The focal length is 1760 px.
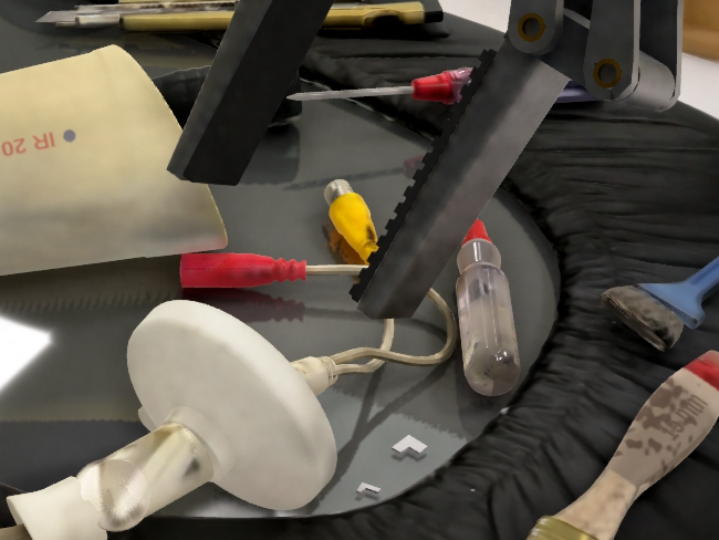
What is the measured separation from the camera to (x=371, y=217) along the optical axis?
59.5 cm

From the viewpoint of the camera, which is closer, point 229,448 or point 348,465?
point 229,448

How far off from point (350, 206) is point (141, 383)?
5.14 inches

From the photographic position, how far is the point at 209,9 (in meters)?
0.68

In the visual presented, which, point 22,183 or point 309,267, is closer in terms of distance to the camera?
point 22,183

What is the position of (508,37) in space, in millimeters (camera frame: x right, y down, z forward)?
(31, -49, 367)

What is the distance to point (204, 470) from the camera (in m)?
0.45

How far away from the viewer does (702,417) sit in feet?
1.62

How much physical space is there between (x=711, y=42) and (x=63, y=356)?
1097 millimetres

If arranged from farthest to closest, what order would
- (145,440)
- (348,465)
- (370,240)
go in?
(370,240) → (348,465) → (145,440)

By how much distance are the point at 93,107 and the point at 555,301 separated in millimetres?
159

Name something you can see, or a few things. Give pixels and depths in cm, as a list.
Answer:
- yellow utility knife (217,18): 67.5 cm
- paint brush (698,403): 49.7 cm

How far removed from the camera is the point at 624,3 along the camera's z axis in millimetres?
350

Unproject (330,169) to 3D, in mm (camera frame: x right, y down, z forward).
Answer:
(-10, -35, 616)

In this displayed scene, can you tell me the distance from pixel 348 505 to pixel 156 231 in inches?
4.31

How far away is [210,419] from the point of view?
446mm

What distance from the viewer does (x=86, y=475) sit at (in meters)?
0.44

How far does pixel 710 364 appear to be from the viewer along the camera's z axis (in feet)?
1.68
